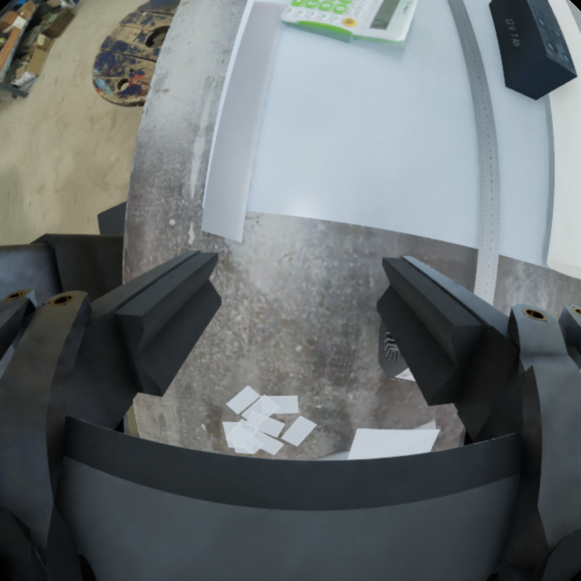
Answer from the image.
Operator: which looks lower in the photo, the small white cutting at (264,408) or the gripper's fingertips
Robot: the small white cutting at (264,408)
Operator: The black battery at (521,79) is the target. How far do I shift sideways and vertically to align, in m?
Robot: right: 0.289 m, up: 0.222 m
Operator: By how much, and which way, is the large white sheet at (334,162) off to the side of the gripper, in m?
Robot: right: 0.033 m
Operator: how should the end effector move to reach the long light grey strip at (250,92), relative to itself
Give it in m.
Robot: left: 0.056 m, up: 0.149 m, forward: 0.199 m
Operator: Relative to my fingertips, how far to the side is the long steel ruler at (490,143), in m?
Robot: right: 0.228 m
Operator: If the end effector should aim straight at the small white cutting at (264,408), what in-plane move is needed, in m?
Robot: left: 0.039 m, down: 0.198 m
